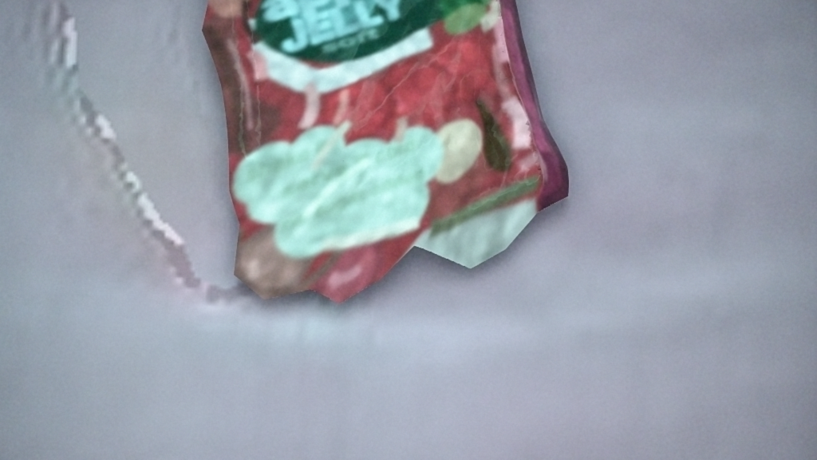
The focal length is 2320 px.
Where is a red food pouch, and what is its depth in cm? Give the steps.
Pixel: (402, 155)
Opposite edges: (229, 157), (542, 116)
Apparent span = sqrt((542 - 229)**2 + (157 - 116)**2) = 316 px
True span ~ 9.2 cm
Distance from the camera = focal length * true span / apparent span = 2320 * 9.2 / 316 = 67.5 cm
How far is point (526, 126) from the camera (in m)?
0.667
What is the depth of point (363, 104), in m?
0.665
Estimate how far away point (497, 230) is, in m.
0.675
